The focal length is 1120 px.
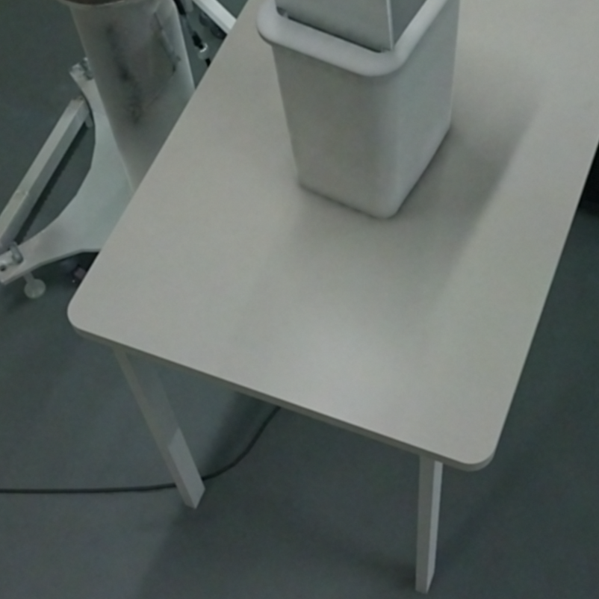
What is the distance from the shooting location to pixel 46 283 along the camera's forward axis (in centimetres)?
246.1

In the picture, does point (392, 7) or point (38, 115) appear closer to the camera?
point (392, 7)

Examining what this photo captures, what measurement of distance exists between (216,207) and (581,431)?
97.1 cm

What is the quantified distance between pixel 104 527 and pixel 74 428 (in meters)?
0.222

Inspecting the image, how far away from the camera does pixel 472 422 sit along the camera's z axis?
1411 mm

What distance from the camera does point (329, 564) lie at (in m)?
2.102

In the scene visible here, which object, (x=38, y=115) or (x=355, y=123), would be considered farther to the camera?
(x=38, y=115)

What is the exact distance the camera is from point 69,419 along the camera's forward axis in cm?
229.4

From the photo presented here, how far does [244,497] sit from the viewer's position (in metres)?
2.181

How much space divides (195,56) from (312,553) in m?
1.283

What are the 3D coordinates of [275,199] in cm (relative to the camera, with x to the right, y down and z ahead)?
(-3.5, -14.3, 160.7)

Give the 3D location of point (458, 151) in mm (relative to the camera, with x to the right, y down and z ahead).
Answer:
(233, -217, 1626)

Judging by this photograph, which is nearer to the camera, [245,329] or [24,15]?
[245,329]

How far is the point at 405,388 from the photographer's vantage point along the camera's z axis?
1443 millimetres

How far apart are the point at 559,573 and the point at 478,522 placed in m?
0.174

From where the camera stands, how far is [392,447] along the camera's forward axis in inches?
86.85

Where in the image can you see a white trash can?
[358,55]

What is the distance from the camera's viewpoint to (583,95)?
5.449ft
